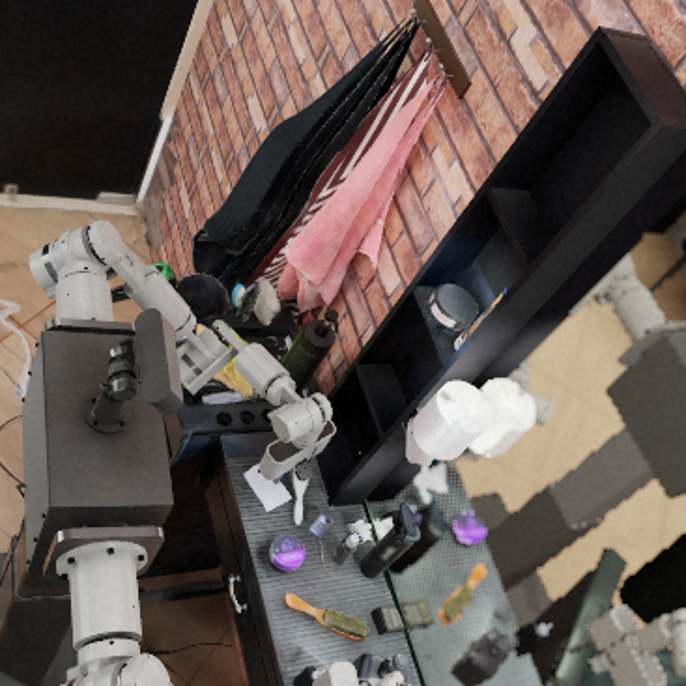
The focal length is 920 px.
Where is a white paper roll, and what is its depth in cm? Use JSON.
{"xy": [462, 406], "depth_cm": 169.5}
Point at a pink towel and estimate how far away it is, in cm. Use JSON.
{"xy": [318, 279], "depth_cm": 211.1}
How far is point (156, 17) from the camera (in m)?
2.943
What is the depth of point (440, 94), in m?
1.824
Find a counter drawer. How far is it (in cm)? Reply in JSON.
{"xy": [230, 561], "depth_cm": 201.9}
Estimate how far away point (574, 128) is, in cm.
148.6
